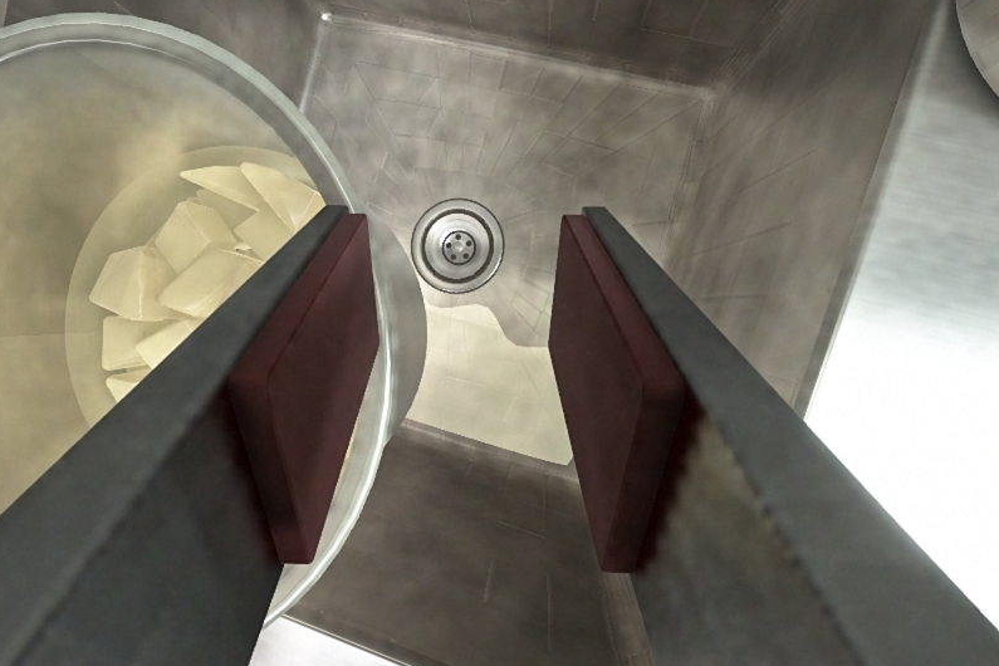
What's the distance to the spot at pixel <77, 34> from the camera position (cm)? 12.8 centimeters
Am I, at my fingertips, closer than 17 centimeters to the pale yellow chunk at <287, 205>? Yes
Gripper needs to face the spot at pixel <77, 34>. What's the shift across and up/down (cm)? Left by 10.2 centimeters; up by 3.4 centimeters
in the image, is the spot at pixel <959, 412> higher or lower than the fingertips Lower
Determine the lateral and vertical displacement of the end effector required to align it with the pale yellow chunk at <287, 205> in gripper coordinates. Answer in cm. Left by 6.9 centimeters; down by 2.2 centimeters
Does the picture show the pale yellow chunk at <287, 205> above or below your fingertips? Above
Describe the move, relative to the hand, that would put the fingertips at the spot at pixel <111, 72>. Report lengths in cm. Left by 10.3 centimeters; up by 2.5 centimeters; forward by 8.5 centimeters
